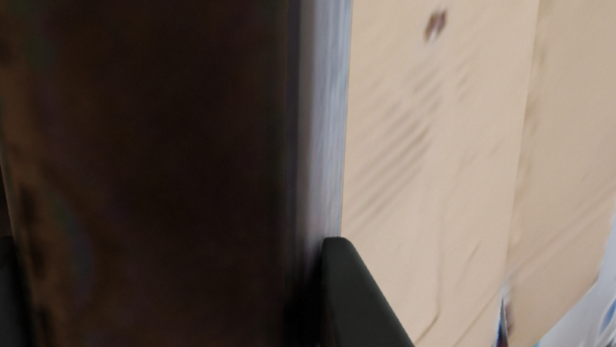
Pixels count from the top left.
Length of the straight line joining point [273, 176] and point [128, 266]? Measure in centimeters. Number only.
Answer: 2.1
Is the distance from the camera to point [224, 217] greater than the distance to point [403, 12]? Return a boolean.
Answer: False
Find the real distance, not the image one, between point [468, 187] and point [403, 12]. Measure in centimeters. Number only.
Answer: 7.8
What distance separates point [128, 266] from the camera? Measure in centimeters. Number only.
Answer: 9.7
dist point [224, 217] to point [176, 23]? Measure in centimeters. Number only.
Answer: 2.0
